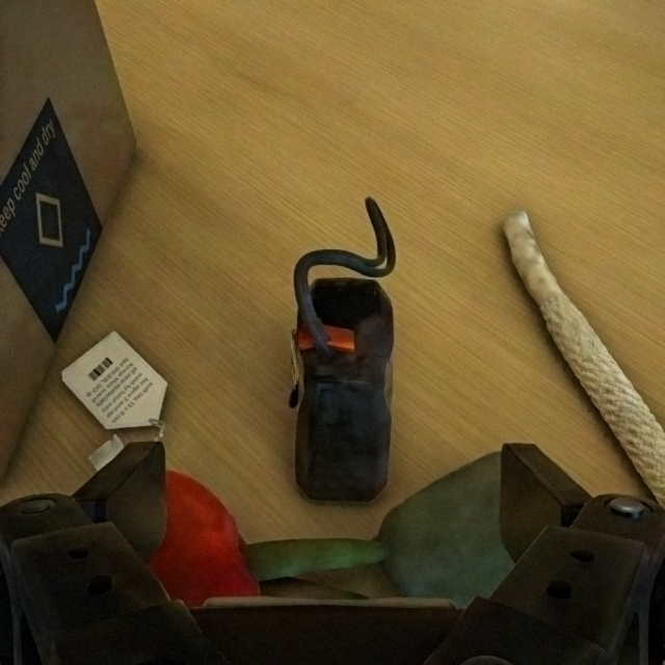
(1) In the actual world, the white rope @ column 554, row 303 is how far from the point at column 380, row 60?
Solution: around 220 millimetres
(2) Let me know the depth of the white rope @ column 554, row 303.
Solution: around 300 millimetres
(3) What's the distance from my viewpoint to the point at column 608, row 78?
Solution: around 419 millimetres
